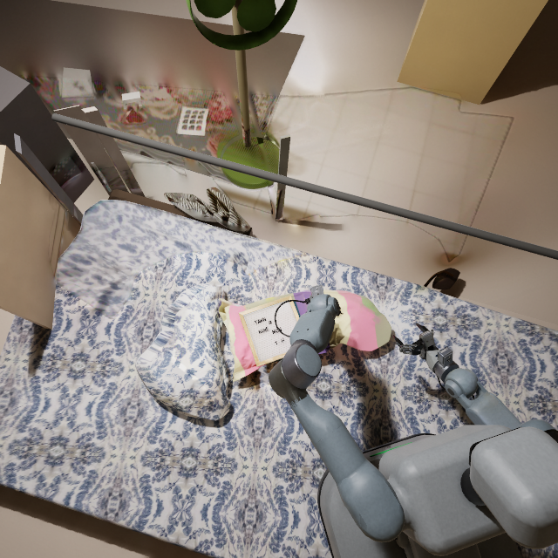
[request] What's farther from the viewpoint: the blue floral pillow at (188, 348) or the spot at (519, 478)?
[reply] The blue floral pillow at (188, 348).
[request] Straight-line distance, the spot at (493, 499) to the grey bed rail at (282, 160) in cm?
[reply] 137 cm.
[request] What's the distance between the spot at (270, 155) and the blue floral pillow at (188, 348) in cm?
[reply] 124 cm.
[request] how far is the spot at (519, 478) from the spot at (267, 317) in real life
Answer in cm.
[reply] 111 cm.
[request] For this image, is the grey bed rail at (282, 160) less than 200 cm away from the camera?
[reply] Yes.
[request] i need the depth for the spot at (267, 317)
Answer in cm.
[reply] 164 cm.
[request] What's the camera's distance to the spot at (323, 302) in cm?
[reply] 127 cm.
[request] What's the depth of the spot at (431, 547) in this frame in cm?
[reply] 82 cm.
